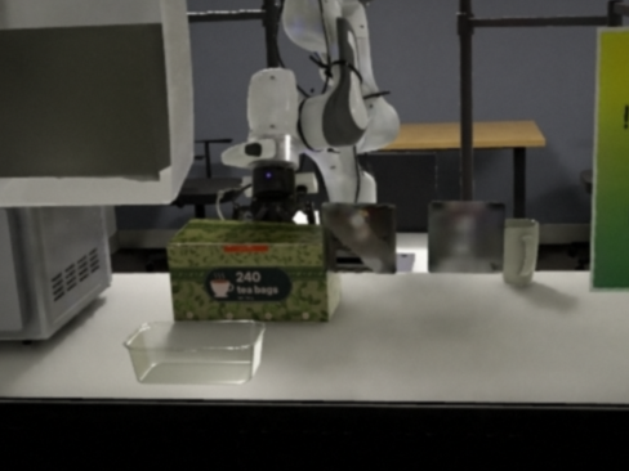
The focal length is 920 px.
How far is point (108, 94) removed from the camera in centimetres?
107.4

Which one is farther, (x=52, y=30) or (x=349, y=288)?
(x=349, y=288)

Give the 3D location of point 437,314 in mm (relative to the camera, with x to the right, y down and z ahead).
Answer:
(191, 123, 1423)

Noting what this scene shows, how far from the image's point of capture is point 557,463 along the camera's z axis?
1.095m

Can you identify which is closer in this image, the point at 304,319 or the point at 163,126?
the point at 163,126

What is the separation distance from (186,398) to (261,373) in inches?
4.44

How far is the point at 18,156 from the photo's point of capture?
111.0 cm

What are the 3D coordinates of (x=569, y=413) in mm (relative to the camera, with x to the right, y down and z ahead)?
(299, 210, 1070)

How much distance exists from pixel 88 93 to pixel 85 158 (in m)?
0.078

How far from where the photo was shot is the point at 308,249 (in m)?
1.391

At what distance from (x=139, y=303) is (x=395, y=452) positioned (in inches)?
24.00

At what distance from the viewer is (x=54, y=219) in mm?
1377

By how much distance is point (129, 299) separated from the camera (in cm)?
158.9

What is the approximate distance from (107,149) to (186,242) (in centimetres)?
36.1

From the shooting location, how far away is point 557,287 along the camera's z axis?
5.002ft

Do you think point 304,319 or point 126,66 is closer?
point 126,66

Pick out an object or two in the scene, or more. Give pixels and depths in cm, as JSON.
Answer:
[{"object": "clear plastic tray", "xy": [188, 357], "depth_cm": 118.3}]

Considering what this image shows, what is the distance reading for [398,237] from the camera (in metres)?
2.508
